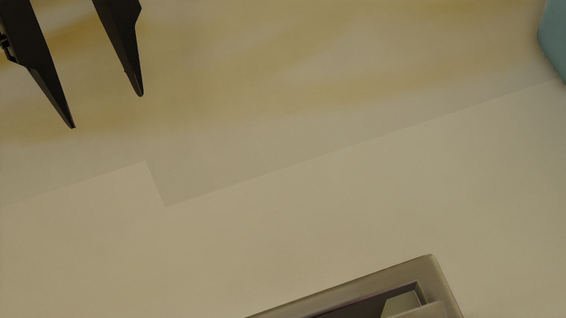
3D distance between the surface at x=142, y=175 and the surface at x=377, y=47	0.12 meters.
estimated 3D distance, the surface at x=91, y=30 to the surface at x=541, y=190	0.21 meters.
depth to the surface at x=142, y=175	0.92 meters.
